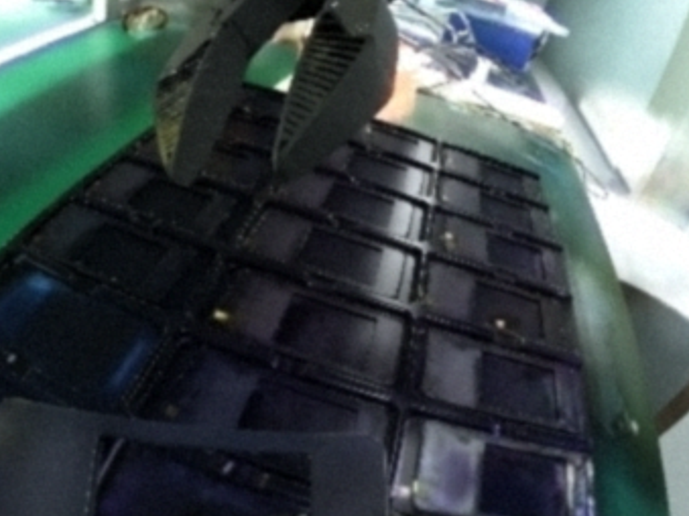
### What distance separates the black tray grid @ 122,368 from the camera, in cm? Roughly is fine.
21

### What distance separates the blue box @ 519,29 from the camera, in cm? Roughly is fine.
99

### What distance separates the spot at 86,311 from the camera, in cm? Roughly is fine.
23

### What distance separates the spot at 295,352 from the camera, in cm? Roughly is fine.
25

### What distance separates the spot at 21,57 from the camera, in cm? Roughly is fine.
54

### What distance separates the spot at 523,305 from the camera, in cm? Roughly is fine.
32

